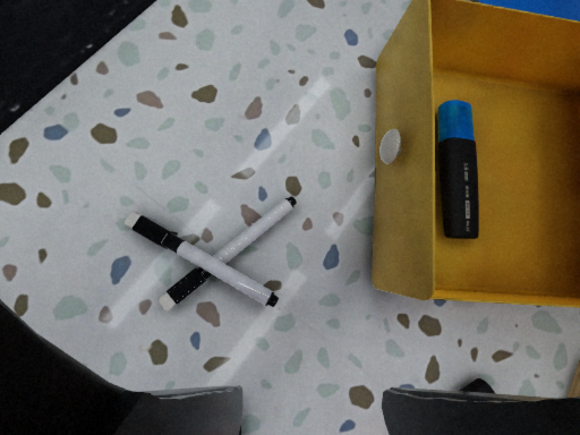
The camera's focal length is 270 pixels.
Q1. Has the blue capped black highlighter at pixel (x=461, y=154) got more than 40cm of space between it and the camera? Format: JSON
A1. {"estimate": false}

Q2. Which one is more in the foreground, the black capped white marker at pixel (x=198, y=257) or point (x=380, y=59)? Format: JSON
A2. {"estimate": "black capped white marker at pixel (x=198, y=257)"}

Q3. Camera distance of point (x=486, y=376) in cm? Format: JSON
A3. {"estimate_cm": 19.9}

